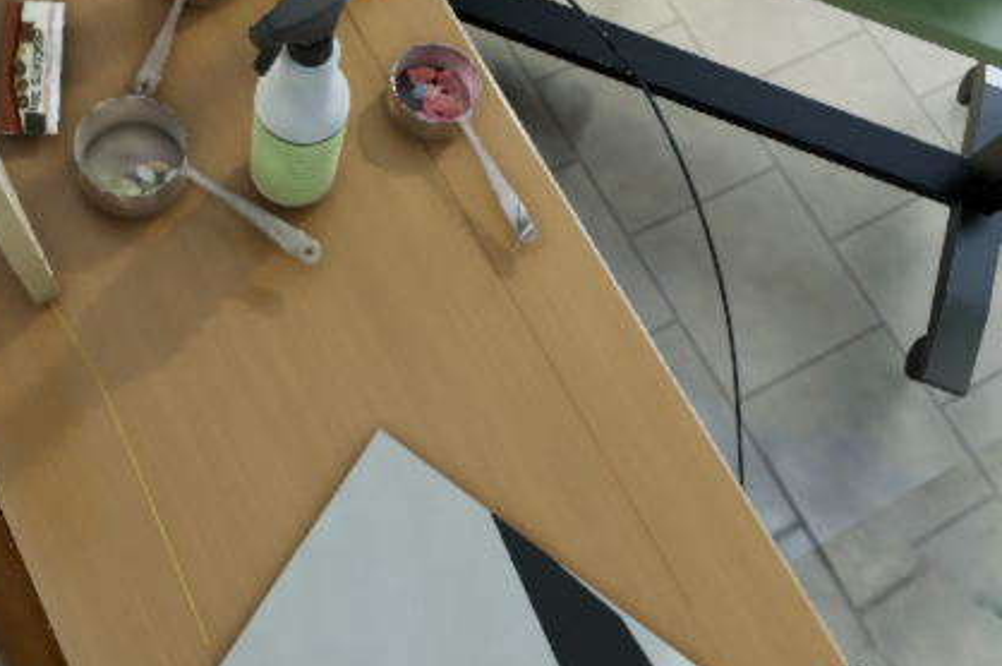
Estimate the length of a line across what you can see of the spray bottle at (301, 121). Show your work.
Actual size ≈ 6.3 cm
Endpoints: (254, 118), (345, 124)
Size in pixels = sqrt((345 - 254)^2 + (124 - 118)^2) = 91 px
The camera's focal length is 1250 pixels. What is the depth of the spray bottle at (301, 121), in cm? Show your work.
Depth = focal length * actual size / size in pixels = 1250 * 6.3 / 91 = 86.5 cm
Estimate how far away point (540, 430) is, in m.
0.935
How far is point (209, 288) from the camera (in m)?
0.941
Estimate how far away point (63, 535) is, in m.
0.861
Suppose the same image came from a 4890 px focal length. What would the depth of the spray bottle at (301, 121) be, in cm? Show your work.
Depth = focal length * actual size / size in pixels = 4890 * 6.3 / 91 = 338.5 cm
